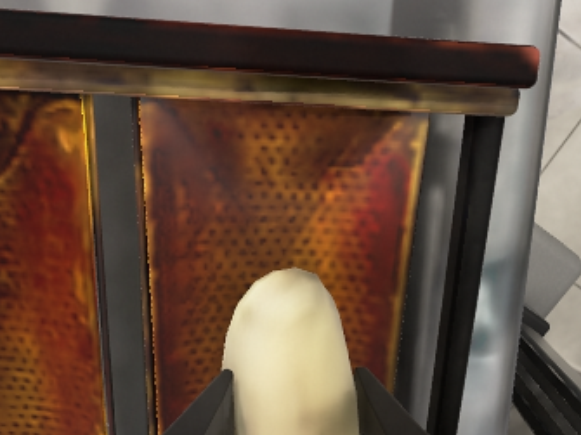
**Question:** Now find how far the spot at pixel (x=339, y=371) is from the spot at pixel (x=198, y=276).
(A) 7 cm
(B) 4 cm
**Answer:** A

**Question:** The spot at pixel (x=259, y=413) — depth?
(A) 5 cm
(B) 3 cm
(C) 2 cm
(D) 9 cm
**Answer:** D

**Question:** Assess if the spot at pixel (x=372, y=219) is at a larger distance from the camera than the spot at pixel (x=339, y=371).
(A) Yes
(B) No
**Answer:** A

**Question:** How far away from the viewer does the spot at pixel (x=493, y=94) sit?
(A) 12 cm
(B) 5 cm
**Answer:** A

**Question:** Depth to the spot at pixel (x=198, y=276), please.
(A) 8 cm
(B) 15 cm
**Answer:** B

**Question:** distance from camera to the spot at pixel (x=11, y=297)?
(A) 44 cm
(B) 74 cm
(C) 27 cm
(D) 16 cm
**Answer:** D

